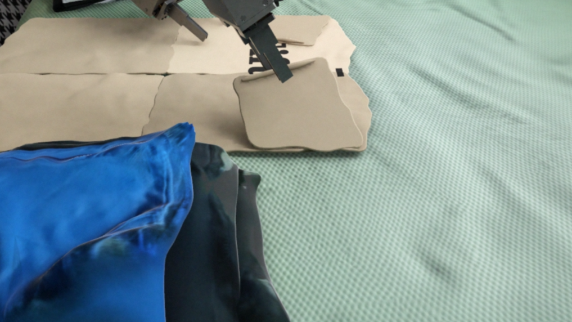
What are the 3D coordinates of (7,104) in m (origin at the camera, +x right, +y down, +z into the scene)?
(-0.376, -0.076, 0.692)

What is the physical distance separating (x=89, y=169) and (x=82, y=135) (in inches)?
7.37

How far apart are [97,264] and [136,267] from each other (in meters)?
0.03

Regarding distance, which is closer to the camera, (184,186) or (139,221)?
(139,221)

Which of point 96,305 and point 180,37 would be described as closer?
point 96,305

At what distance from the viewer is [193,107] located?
69.4 centimetres

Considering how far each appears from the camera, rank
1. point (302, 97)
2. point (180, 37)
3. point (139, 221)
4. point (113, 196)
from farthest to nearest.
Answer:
1. point (180, 37)
2. point (302, 97)
3. point (113, 196)
4. point (139, 221)

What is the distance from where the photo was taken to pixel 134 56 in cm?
81.5

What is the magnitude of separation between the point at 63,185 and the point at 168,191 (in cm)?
9.6

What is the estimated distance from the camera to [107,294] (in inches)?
13.49

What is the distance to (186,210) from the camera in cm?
42.6

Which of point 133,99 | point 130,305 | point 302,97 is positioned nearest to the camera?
point 130,305

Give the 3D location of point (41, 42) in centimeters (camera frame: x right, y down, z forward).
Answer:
(-40.6, -19.6, 85.1)

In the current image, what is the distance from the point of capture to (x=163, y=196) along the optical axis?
44.0cm

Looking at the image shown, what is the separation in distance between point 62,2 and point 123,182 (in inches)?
26.78

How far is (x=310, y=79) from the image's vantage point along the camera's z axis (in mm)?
637

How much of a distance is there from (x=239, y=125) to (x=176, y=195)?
8.99 inches

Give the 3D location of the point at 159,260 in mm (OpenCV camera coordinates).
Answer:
(-90, 70, 363)

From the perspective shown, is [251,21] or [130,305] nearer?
[130,305]

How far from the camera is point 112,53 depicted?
0.83 meters

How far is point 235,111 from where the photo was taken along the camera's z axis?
684 mm

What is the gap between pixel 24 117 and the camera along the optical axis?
2.182ft
